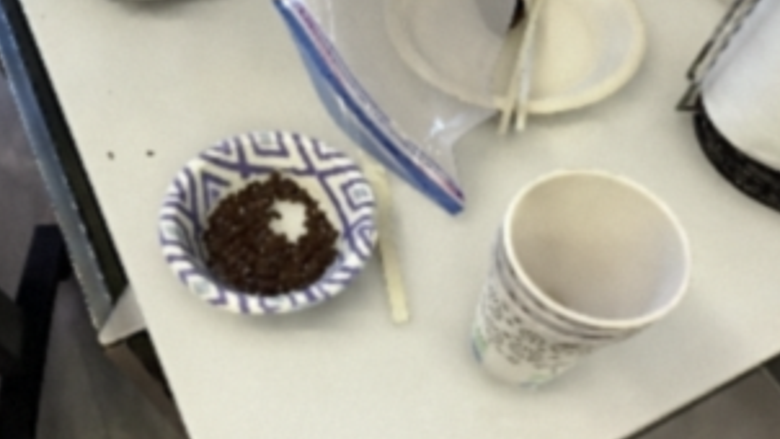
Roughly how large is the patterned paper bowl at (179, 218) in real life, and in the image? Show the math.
Actual size ≈ 14.9 cm
Edges: (160, 222), (376, 222)
Apparent size = 376 − 160 = 216 px
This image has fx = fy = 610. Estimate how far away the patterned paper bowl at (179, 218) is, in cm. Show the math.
Depth = focal length × actual size / apparent size = 610 × 14.9 / 216 = 42.1 cm
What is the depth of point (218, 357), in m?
0.41
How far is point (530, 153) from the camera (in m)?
0.49
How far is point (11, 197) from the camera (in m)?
1.52
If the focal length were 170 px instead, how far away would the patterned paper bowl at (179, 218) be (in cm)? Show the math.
Depth = focal length × actual size / apparent size = 170 × 14.9 / 216 = 11.7 cm
